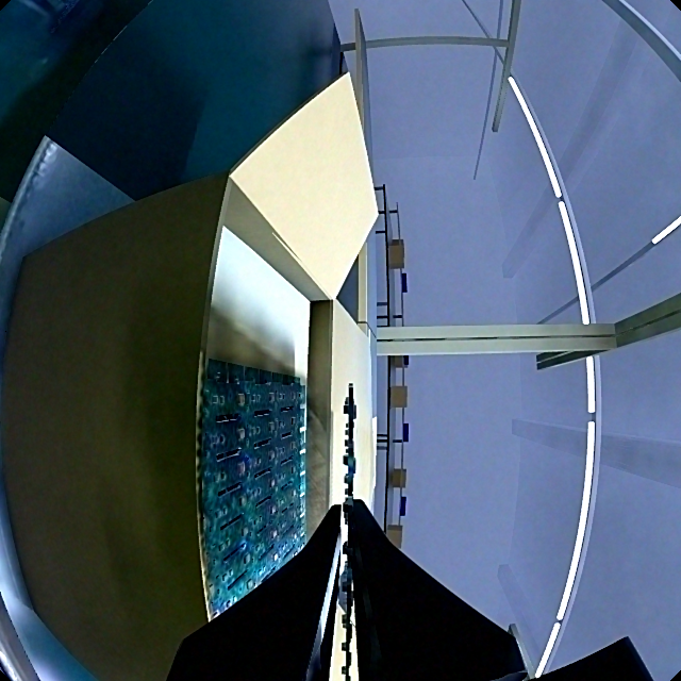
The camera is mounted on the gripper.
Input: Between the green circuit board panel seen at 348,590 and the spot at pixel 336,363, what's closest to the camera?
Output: the green circuit board panel seen at 348,590
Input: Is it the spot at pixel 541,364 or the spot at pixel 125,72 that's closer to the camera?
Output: the spot at pixel 125,72
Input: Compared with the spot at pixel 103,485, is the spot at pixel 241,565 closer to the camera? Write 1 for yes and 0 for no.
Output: 0
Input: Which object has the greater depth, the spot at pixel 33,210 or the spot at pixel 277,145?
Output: the spot at pixel 33,210
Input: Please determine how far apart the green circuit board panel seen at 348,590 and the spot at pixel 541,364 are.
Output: 189.3cm
